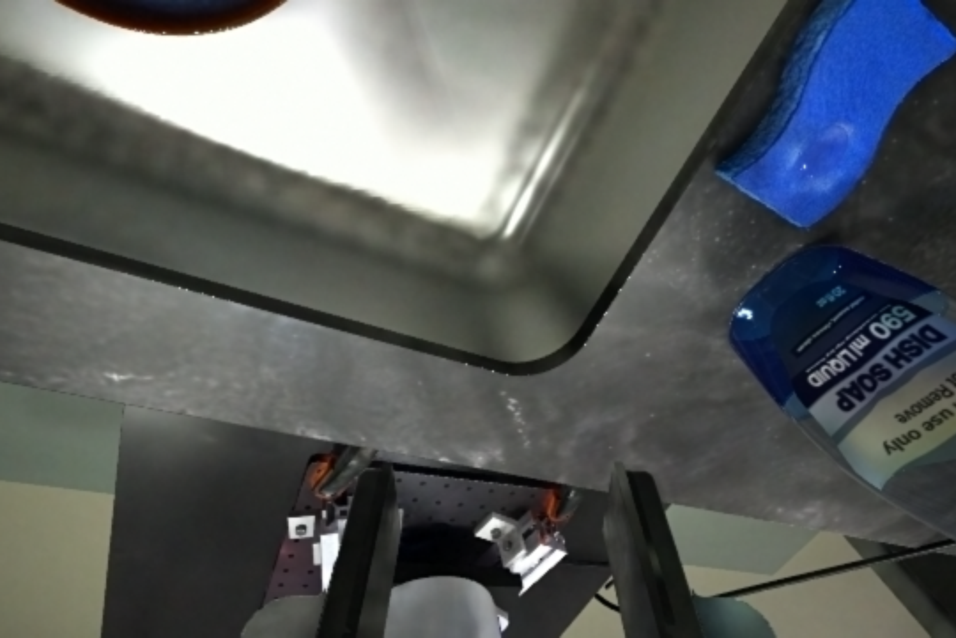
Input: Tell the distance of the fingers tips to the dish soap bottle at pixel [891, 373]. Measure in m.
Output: 0.255 metres
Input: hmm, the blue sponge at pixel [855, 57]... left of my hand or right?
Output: right
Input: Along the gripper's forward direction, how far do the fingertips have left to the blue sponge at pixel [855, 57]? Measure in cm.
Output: 20.4 centimetres
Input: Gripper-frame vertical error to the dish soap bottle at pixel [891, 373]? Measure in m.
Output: 0.069 metres down
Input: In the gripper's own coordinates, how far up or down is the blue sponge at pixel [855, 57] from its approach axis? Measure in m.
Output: 0.071 metres up
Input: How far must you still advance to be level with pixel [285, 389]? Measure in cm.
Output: 17.2 centimetres
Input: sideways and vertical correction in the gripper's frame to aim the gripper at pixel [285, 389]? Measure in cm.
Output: 12.5 centimetres left; 10.4 centimetres down
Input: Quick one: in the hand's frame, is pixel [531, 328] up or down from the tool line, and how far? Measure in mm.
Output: 112 millimetres down
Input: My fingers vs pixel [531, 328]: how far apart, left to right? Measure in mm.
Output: 28 millimetres right
